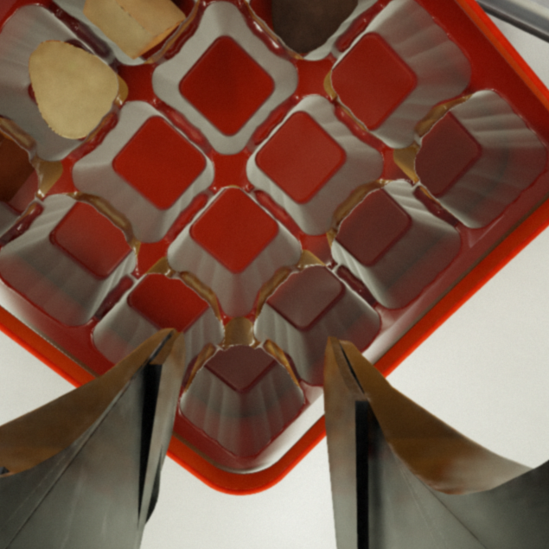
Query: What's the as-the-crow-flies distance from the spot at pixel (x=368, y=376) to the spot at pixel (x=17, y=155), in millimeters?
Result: 167
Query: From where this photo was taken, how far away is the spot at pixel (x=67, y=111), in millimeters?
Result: 209
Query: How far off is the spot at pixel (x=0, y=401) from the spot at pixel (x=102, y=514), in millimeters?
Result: 196
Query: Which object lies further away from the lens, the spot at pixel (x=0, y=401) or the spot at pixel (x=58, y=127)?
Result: spot at pixel (x=0, y=401)
